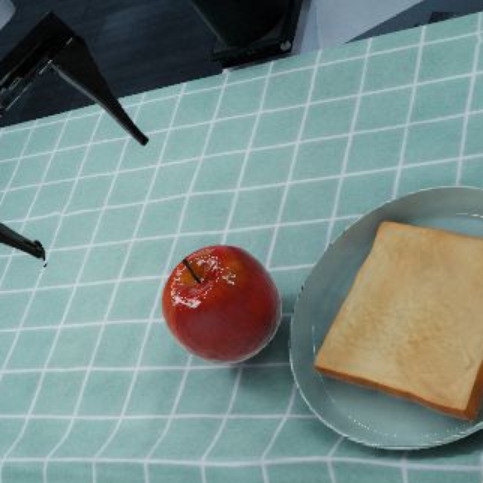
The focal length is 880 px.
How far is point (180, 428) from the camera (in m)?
0.60
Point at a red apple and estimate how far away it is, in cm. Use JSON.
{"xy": [242, 305], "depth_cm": 55.6}
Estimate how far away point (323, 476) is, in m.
0.52
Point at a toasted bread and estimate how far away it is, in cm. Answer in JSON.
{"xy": [417, 305], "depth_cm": 53.9}
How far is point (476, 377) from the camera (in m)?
0.49
